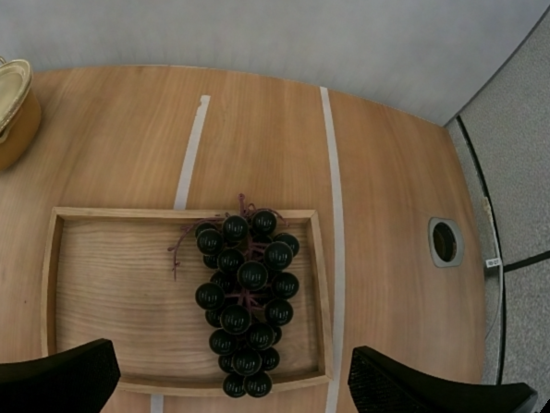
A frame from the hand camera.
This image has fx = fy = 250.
nearer the camera? the spot at 36,262 or the spot at 355,27
Return JSON.
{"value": "spot at 36,262"}
Camera-wise, the spot at 402,226 or the spot at 109,255, which is closer? Return JSON.
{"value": "spot at 109,255"}
Need depth of the spot at 61,28 from the camera. (in meters) Round it. Return JSON.
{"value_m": 0.19}
distance from camera to the spot at 444,285, in meters? Round it. Return JSON.
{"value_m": 0.26}
Distance, the spot at 355,27 to the spot at 444,285, in meters? Round it. Return JSON.
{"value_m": 0.34}
How far is the spot at 281,200 from where the picture was taken, in meters? Round it. Return JSON.
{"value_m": 0.25}
